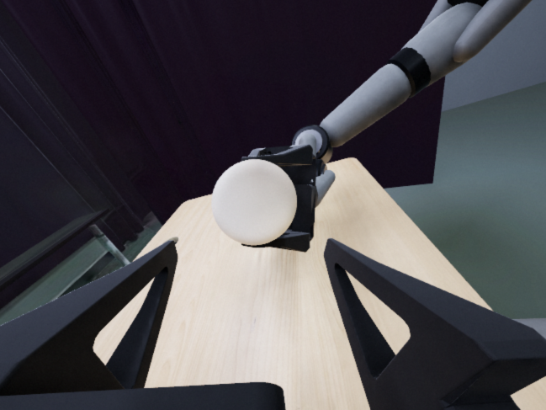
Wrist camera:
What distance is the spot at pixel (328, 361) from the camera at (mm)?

200 mm.

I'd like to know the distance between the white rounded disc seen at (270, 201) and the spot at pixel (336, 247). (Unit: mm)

55 mm.

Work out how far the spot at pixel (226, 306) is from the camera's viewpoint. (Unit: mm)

284 mm.

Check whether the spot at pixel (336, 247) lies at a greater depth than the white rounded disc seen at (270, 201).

Nope.

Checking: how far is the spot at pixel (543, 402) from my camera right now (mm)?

154 mm.

